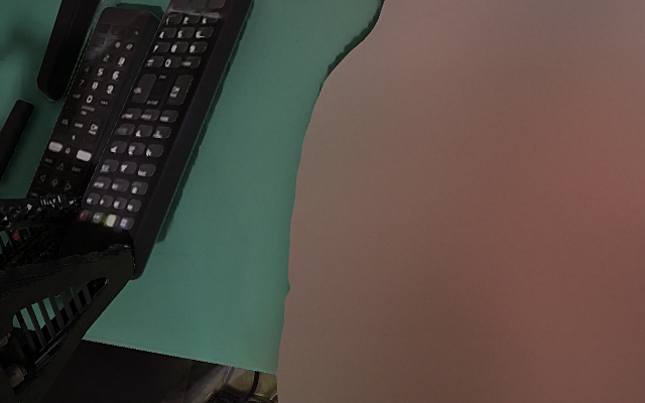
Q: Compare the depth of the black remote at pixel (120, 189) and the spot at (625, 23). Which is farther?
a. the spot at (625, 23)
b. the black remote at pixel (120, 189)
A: b
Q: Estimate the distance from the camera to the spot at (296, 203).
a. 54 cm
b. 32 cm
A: b
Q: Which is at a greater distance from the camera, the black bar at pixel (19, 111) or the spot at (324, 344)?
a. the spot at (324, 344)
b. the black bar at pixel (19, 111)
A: b
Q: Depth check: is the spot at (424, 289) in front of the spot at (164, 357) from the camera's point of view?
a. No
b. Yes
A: b
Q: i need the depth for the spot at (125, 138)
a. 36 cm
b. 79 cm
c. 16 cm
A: a
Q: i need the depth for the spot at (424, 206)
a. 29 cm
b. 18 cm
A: a
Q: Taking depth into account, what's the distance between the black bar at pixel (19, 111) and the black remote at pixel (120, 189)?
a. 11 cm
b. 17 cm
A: b
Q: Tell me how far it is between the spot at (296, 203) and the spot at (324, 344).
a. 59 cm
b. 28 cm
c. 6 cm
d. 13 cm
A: c
